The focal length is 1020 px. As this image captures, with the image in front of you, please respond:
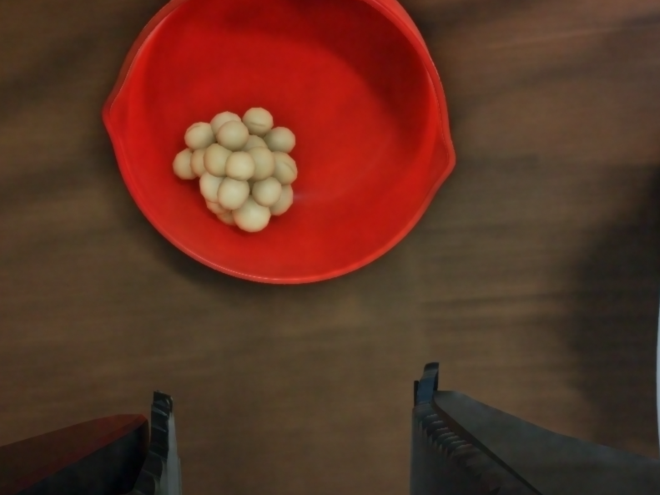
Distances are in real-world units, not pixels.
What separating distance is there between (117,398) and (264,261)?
0.238ft

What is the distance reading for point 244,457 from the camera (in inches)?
10.61

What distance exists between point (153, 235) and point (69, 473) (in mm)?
165

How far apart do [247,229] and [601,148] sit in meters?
0.081

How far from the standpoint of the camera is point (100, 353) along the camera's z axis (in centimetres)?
25.5

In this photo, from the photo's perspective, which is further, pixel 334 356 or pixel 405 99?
pixel 334 356

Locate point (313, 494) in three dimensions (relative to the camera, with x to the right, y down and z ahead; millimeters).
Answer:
(-5, 67, 275)

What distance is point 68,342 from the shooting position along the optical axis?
0.254 meters

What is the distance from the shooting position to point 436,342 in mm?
252

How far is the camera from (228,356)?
0.255m

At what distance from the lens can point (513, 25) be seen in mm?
214

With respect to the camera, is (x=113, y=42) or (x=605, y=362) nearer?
(x=113, y=42)

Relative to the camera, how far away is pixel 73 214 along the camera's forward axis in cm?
23.7

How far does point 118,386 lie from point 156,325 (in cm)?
2.1

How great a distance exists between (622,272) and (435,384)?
5.39 inches

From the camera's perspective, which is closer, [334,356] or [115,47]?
[115,47]

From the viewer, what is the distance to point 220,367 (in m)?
0.256

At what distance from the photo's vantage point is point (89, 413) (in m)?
0.264

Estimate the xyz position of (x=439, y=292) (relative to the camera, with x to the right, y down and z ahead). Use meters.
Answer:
(0.026, 0.011, 0.245)

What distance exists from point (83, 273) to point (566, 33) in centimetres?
12.4

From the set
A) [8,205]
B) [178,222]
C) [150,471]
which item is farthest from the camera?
[8,205]

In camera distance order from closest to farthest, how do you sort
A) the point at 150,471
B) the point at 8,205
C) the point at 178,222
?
the point at 150,471 → the point at 178,222 → the point at 8,205

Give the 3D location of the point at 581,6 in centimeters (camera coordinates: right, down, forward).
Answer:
(5.2, -5.0, 21.2)
